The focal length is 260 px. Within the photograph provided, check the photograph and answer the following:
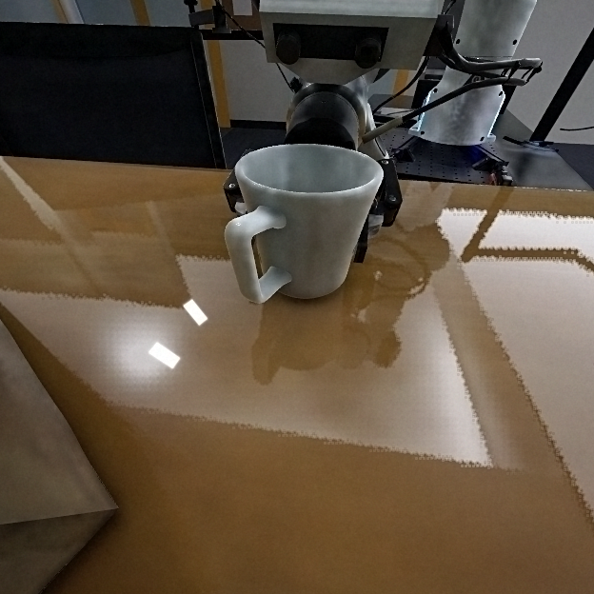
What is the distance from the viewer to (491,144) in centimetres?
71.4

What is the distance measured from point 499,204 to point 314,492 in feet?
1.30

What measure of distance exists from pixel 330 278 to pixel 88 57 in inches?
26.27

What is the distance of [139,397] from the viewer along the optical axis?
5.88 inches

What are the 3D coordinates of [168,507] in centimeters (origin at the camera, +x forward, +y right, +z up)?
(11.4, -5.8, -9.5)

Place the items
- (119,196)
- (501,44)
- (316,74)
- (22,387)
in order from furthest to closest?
(501,44), (119,196), (316,74), (22,387)

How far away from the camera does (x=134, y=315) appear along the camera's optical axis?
0.19m

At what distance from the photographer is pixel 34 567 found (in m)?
0.09

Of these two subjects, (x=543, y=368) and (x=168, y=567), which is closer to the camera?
(x=168, y=567)

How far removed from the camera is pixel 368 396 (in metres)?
0.15

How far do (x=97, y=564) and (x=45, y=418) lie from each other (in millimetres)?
65

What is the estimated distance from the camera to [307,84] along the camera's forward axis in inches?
10.05

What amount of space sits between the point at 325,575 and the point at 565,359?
0.20 metres

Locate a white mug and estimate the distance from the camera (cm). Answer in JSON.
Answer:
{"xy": [308, 205], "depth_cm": 13.8}

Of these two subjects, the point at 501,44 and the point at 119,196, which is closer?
the point at 119,196

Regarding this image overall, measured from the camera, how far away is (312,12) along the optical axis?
19.2 cm

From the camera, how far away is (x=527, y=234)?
0.29m

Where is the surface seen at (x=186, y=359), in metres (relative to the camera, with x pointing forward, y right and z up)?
(0.168, -0.073, -0.041)
